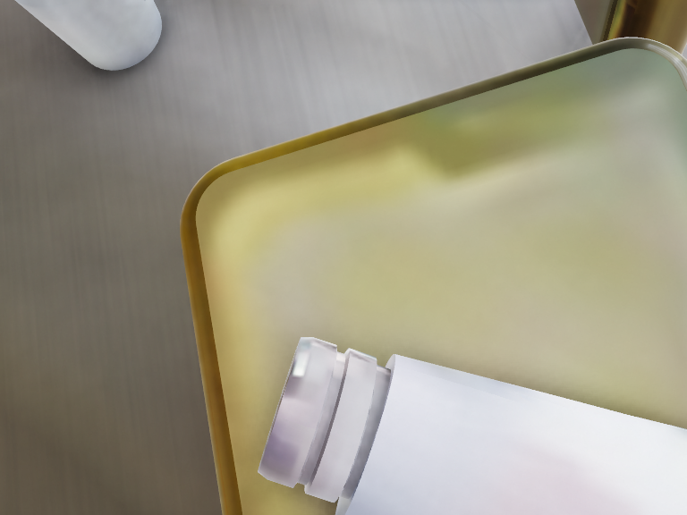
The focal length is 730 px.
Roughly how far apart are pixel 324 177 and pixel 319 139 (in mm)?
12

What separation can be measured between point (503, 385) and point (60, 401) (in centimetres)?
27.5

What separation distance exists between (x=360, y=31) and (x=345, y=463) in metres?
0.310

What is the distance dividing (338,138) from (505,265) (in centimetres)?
5.8

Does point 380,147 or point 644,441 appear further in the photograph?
point 380,147

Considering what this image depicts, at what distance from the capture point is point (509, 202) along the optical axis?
0.187m

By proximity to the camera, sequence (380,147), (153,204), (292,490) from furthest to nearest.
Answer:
(153,204)
(380,147)
(292,490)

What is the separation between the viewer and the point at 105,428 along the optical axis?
1.162ft

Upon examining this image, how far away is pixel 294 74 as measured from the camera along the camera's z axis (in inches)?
15.70

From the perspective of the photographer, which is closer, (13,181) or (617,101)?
(617,101)

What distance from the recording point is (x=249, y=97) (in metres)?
0.399

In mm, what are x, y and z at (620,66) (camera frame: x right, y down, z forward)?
(73, -51, 194)

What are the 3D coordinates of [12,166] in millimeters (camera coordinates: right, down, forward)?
(-186, -51, 412)

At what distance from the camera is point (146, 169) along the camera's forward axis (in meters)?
0.396

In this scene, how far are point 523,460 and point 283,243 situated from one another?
0.279 ft

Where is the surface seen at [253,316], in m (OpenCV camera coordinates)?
(-0.023, 0.015, 0.190)

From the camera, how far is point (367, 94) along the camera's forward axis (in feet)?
1.270

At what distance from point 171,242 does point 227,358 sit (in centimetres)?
20.4

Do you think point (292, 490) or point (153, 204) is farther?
point (153, 204)

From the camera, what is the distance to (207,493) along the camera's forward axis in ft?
1.102

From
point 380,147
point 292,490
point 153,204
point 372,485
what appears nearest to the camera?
point 372,485

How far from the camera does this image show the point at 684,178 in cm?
18.2

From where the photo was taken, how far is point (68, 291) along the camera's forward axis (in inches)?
15.00
